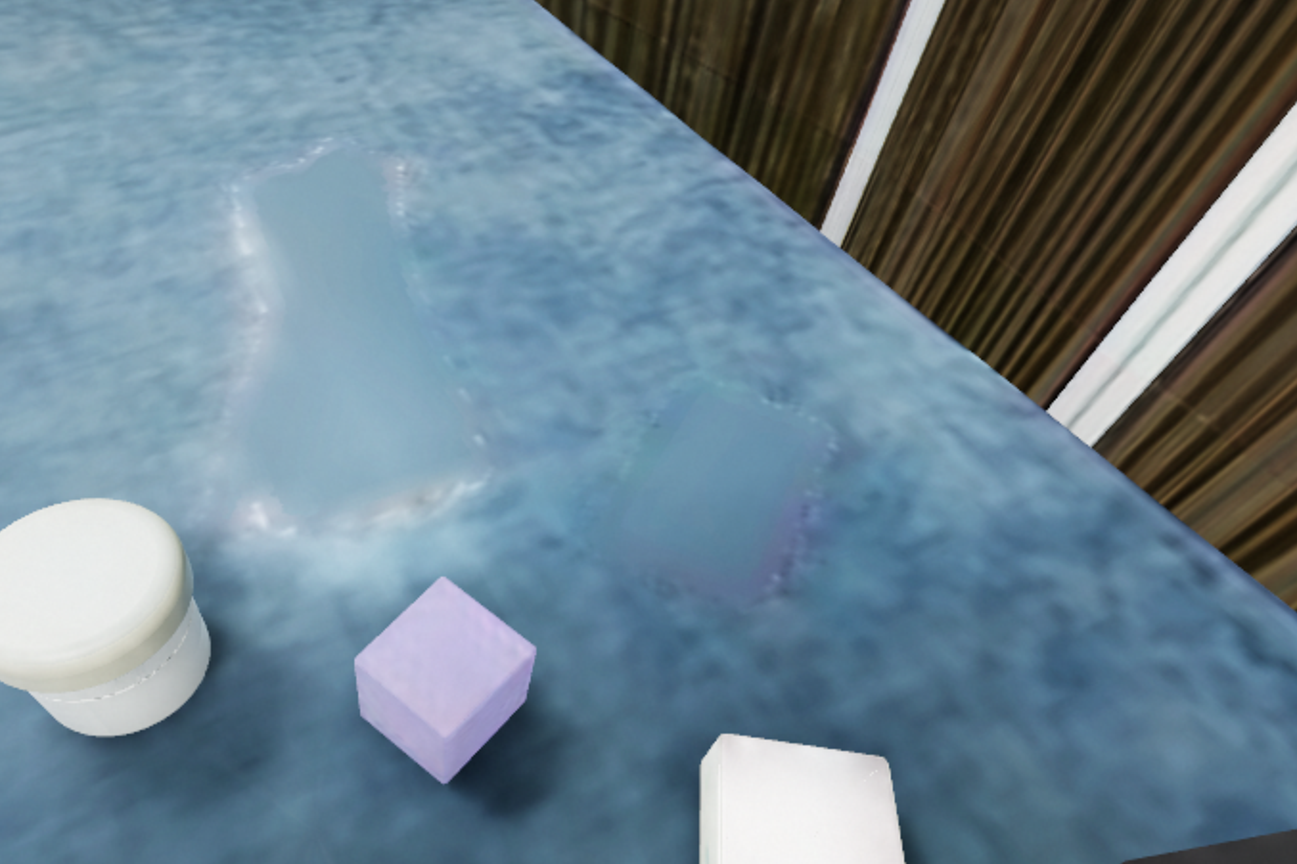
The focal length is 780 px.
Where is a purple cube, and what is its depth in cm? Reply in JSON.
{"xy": [443, 707], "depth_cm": 20.5}
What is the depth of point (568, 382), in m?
0.342
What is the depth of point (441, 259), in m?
0.391
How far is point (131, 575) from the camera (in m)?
0.202
